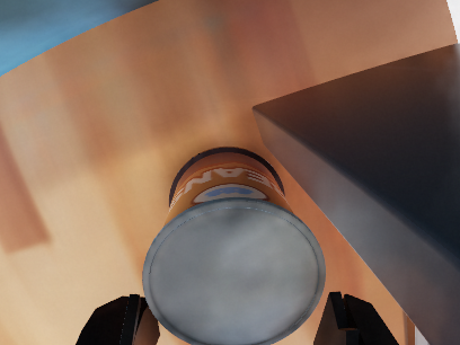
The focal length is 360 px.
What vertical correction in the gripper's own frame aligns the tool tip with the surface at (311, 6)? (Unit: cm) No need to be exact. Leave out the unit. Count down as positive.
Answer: -8
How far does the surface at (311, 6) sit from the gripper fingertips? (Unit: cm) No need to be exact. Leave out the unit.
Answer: 11
